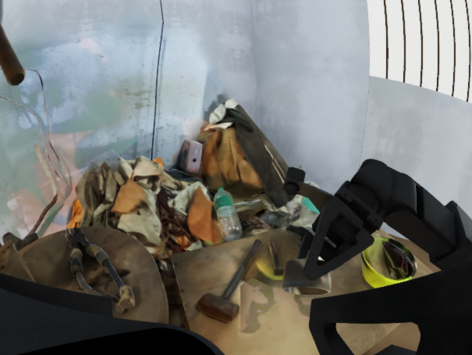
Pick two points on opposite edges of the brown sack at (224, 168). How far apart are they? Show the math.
Physical size ≈ 22.4 cm
Endpoints: (203, 180), (247, 157)
Size in the image = sqrt((247 - 203)^2 + (180 - 157)^2) = 50 px
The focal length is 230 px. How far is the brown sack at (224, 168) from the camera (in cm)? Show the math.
Distance from the camera = focal length * physical size / size in the image = 230 * 22.4 / 50 = 103.0 cm
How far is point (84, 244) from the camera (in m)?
0.32
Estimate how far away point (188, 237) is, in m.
0.83
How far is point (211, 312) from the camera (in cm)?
49.6
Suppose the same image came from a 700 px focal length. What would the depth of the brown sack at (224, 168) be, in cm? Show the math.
Distance from the camera = focal length * physical size / size in the image = 700 * 22.4 / 50 = 313.6 cm
